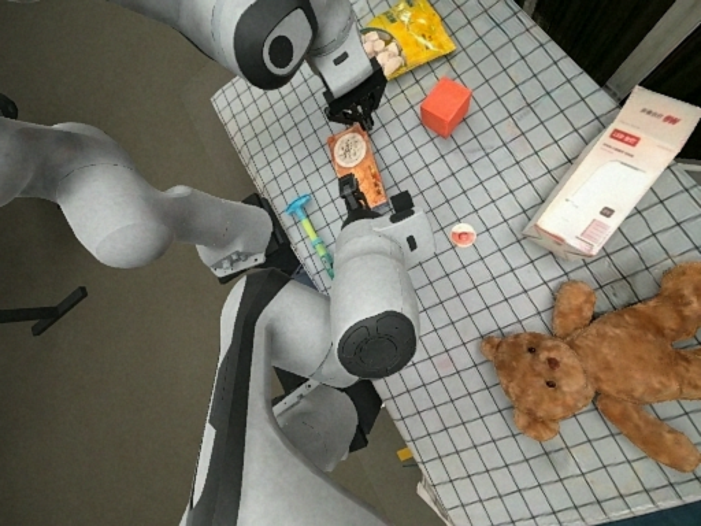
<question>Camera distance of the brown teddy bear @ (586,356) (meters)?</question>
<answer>0.451 metres</answer>
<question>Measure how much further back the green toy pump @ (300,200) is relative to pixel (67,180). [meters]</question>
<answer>0.314 metres</answer>
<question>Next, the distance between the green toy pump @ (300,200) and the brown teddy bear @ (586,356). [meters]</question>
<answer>0.637 metres</answer>
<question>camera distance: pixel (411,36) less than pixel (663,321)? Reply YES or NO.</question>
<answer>NO</answer>
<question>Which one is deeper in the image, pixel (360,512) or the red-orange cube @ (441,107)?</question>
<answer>The red-orange cube @ (441,107)</answer>
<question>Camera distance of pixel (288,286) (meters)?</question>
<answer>0.291 metres</answer>
